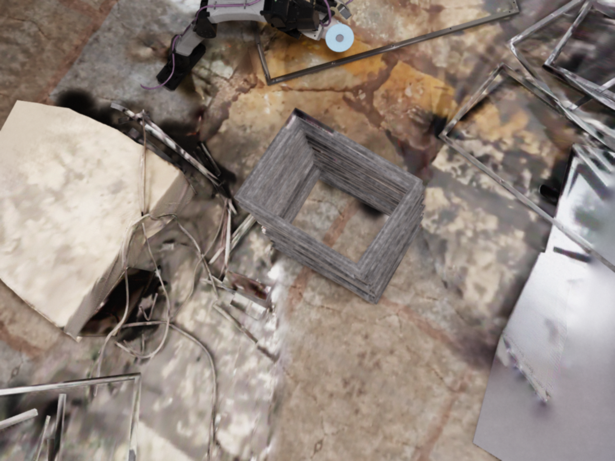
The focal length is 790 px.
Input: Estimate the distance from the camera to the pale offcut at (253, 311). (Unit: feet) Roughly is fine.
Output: 8
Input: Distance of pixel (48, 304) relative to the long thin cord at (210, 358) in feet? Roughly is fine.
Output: 2
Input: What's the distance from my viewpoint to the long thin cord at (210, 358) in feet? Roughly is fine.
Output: 8
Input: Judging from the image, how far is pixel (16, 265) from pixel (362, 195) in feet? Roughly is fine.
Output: 4
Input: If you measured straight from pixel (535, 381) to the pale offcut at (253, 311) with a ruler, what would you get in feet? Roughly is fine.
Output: 3
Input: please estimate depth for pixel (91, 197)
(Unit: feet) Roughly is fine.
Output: 9
